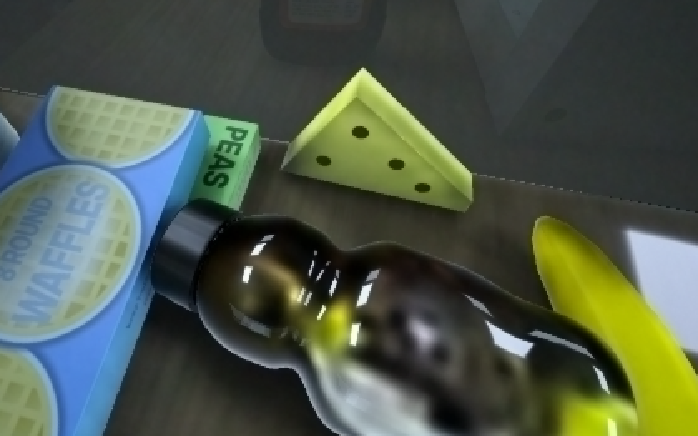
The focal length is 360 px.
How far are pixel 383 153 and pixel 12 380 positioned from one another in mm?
153

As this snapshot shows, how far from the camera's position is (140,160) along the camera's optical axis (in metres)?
0.127

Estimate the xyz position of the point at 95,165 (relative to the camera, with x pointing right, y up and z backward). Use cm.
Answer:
(-9.9, 2.1, -12.4)

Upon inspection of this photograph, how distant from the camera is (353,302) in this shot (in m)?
0.109

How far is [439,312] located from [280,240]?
0.050 m

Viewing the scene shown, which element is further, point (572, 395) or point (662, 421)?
point (662, 421)

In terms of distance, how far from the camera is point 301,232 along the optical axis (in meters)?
0.120

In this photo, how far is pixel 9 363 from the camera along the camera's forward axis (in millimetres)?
101

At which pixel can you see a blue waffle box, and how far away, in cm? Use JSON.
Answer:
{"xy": [47, 237], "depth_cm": 11.3}

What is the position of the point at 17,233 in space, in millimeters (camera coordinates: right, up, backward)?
(-120, -5, -112)

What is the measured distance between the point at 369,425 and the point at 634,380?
3.44 inches

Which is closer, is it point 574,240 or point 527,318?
point 527,318

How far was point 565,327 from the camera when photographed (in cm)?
12.0

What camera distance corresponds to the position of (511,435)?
10.2 centimetres

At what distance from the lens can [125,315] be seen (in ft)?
0.369

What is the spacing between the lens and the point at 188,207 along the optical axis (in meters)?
0.118

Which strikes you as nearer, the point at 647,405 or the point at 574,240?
the point at 647,405
